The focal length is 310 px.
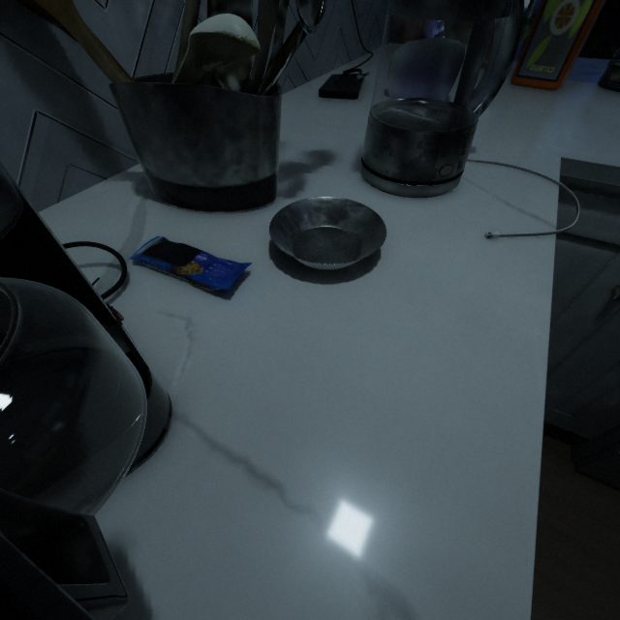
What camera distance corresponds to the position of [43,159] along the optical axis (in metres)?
0.421

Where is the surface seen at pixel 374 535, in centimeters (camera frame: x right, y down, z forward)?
(3.9, 13.8, 18.9)

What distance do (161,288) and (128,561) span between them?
0.770 ft

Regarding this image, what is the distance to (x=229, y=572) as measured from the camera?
17.9 centimetres

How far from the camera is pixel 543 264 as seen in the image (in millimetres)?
353

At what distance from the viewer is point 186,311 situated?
311mm

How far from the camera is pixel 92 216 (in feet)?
1.407

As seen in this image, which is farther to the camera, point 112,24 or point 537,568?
point 537,568

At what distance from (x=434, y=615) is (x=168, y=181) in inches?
19.10

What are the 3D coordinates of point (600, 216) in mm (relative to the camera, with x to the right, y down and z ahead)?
(550, -177, 588)

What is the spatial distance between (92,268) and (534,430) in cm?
45.6

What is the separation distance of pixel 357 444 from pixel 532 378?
6.28 inches

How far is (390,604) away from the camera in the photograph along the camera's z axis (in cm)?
16.9

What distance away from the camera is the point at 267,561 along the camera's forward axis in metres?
0.182

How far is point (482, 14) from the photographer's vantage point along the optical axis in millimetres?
314

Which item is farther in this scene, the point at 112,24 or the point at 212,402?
the point at 112,24

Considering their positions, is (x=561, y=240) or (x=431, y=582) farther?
(x=561, y=240)
